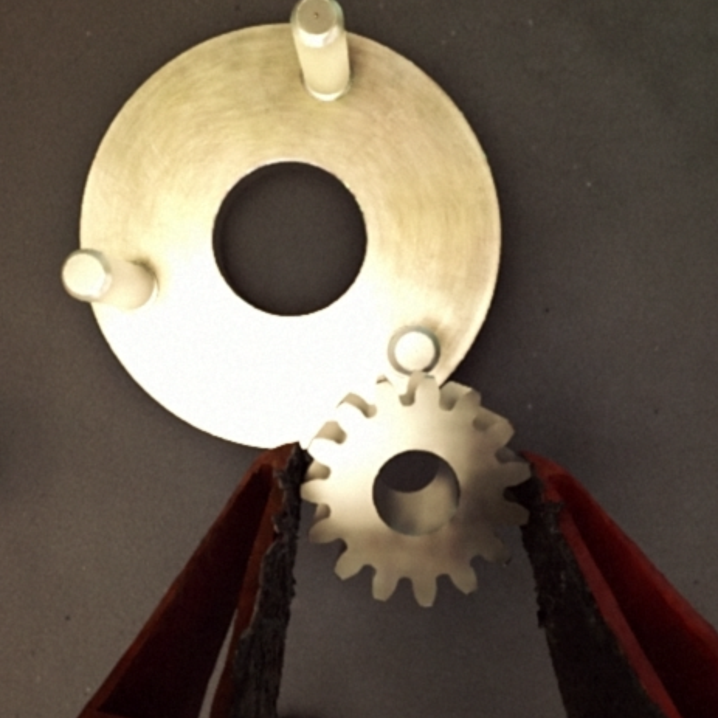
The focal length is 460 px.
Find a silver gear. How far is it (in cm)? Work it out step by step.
Position in the image: (455, 534)
Opposite edges: (338, 576), (488, 410)
Size in pixels = √((488 - 338)² + (576 - 410)²) = 224 px
Actual size ≈ 4.3 cm
Depth = focal length × actual size / size in pixels = 460 × 4.3 / 224 = 8.8 cm
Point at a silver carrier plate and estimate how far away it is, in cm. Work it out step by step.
Position in the image: (334, 89)
Opposite edges: (121, 362), (457, 107)
Size in pixels = √((457 - 121)² + (362 - 107)²) = 422 px
Actual size ≈ 13.7 cm
Depth = focal length × actual size / size in pixels = 460 × 13.7 / 422 = 14.9 cm
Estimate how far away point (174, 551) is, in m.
0.163
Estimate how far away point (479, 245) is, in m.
0.150
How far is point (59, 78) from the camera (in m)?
0.158
